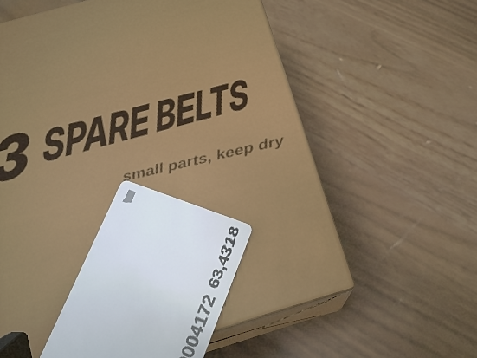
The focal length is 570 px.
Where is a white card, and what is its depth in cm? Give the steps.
Pixel: (153, 246)
Edge pixels: (82, 267), (218, 319)
Span in the image = √((218 - 82)² + (319 - 267)²) = 146 px
Real span ≈ 5.4 cm
Depth = focal length · real span / span in the image = 570 · 5.4 / 146 = 21.1 cm
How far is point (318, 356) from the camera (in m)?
0.279
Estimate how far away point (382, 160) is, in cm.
31.2
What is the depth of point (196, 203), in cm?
21.8
